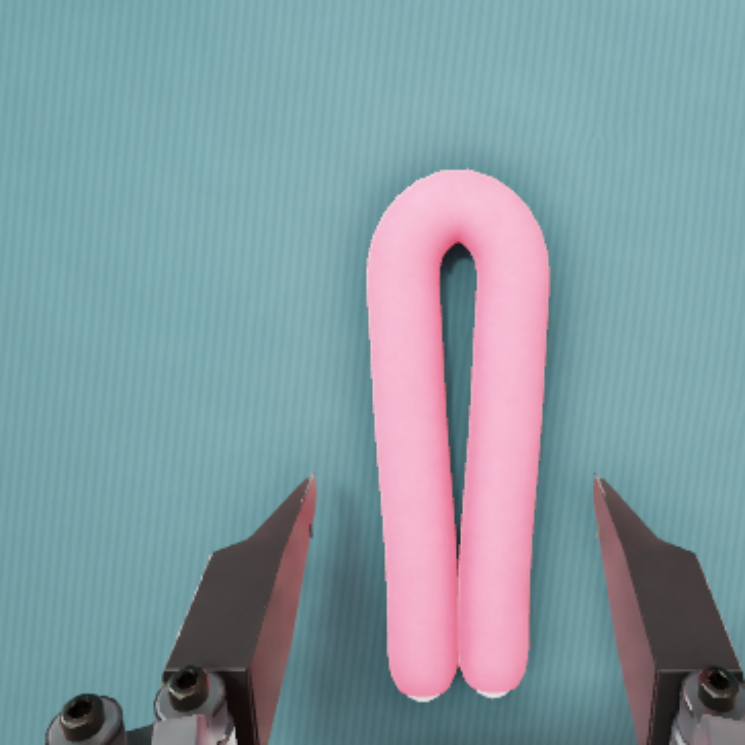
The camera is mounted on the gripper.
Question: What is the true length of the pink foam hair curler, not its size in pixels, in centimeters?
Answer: About 11.5 cm.

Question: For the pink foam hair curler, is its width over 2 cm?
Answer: Yes.

